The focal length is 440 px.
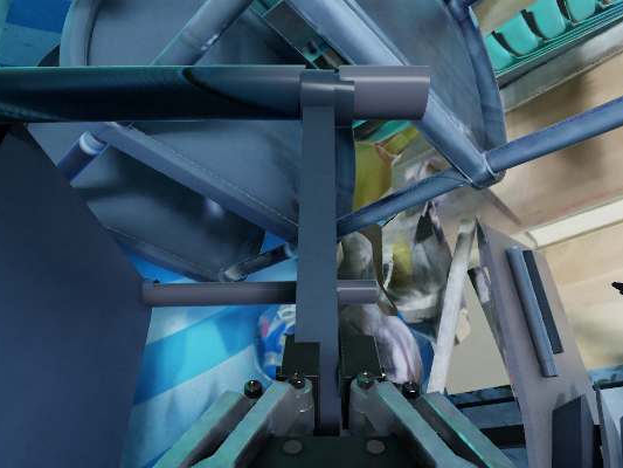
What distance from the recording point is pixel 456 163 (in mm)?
440

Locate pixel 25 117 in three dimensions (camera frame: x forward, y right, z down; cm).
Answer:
(23.7, -15.1, -6.2)

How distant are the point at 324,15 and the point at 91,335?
298mm

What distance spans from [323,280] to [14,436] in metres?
0.224

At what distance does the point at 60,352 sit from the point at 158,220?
41.9cm

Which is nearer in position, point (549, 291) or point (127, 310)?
point (127, 310)

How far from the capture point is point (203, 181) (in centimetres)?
49.4

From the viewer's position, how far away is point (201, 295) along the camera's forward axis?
0.441 meters

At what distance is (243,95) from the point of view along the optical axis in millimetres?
224

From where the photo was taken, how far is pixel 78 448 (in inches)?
13.02

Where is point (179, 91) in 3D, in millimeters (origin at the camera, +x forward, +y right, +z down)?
(224, -66, -72)

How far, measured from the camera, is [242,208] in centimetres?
53.4

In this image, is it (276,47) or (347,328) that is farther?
(276,47)

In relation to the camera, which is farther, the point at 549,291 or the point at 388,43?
the point at 549,291

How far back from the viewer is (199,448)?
0.327 ft

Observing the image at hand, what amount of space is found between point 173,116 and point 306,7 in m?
0.142

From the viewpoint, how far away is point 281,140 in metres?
0.643
